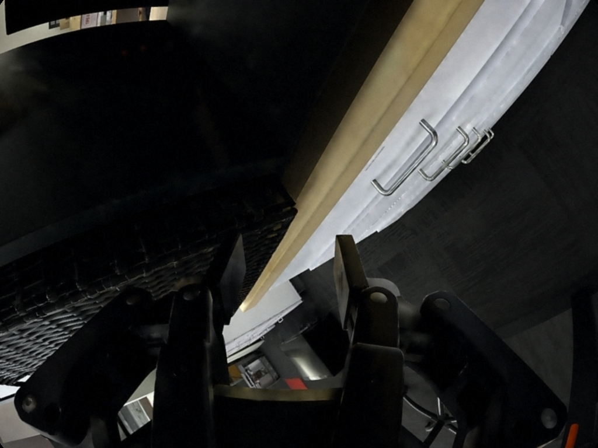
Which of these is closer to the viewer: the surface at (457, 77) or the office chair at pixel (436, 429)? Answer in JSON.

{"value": "surface at (457, 77)"}

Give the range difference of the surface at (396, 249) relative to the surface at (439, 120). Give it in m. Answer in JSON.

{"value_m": 0.914}

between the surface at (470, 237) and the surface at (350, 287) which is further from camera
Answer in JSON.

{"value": "surface at (470, 237)"}

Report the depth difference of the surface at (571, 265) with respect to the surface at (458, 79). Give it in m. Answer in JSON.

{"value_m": 0.344}

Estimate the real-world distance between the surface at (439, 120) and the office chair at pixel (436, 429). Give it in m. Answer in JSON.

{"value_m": 1.594}

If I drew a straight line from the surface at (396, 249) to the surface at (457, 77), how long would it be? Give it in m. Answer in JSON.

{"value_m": 1.077}

